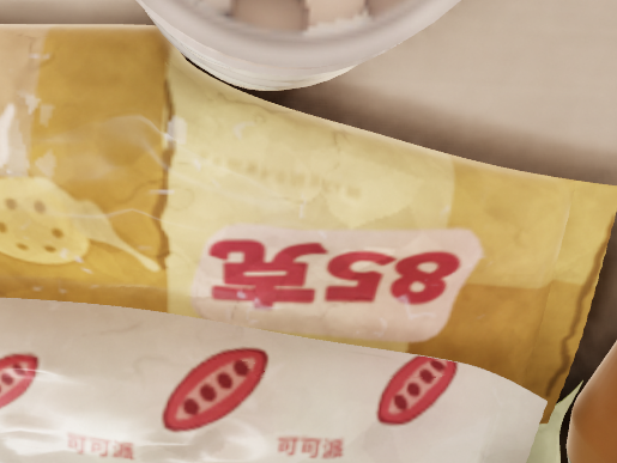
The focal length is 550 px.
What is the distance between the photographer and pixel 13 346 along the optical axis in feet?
0.330

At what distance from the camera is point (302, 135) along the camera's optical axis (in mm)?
113

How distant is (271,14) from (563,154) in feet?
0.354

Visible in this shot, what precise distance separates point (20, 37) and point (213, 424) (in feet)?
0.270

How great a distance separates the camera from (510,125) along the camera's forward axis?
0.147 meters

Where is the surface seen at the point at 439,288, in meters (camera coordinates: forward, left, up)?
(0.126, -0.028, -0.014)

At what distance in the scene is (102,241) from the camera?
108 millimetres

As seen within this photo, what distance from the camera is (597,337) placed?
0.161 metres

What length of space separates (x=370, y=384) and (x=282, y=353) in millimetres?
19

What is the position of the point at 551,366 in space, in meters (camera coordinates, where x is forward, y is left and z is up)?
(0.140, -0.059, -0.034)

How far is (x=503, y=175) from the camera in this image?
0.407 feet

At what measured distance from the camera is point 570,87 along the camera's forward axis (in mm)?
147

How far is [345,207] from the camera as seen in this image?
11.1 cm

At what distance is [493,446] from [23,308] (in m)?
0.109

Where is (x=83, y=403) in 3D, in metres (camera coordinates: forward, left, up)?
(0.099, 0.044, -0.033)

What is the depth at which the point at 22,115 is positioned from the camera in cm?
10.3

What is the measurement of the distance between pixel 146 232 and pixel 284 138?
3.3 cm
